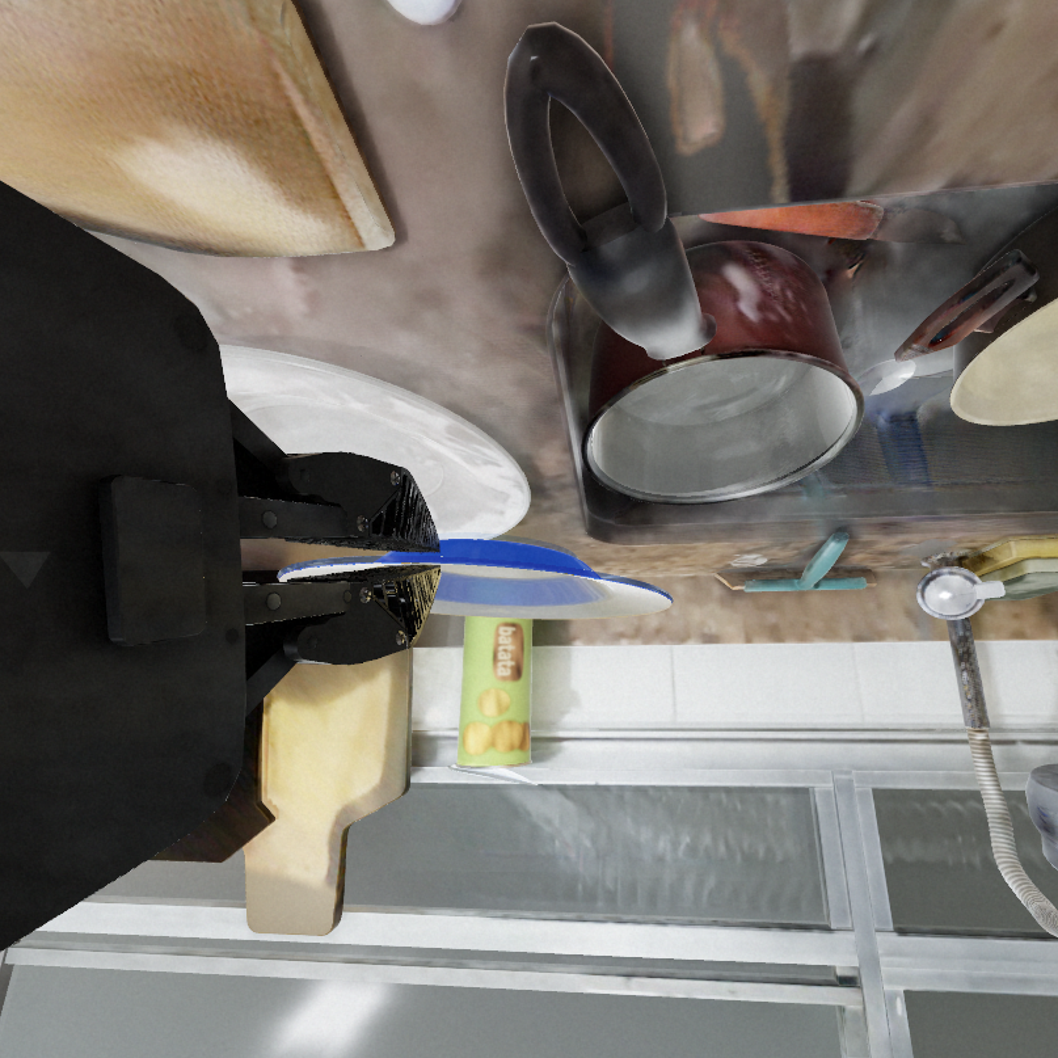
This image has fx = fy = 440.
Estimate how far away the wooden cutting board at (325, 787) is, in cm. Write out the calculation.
Physical span ≈ 15.8 cm
Endpoints: (262, 779), (398, 798)
Apparent span = √((398 − 262)² + (798 − 779)²) = 137 px
Distance = focal length × physical span ÷ apparent span = 440 × 15.8 ÷ 137 = 50.7 cm
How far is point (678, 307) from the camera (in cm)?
16.4
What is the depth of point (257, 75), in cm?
10.1
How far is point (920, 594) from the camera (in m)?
0.426
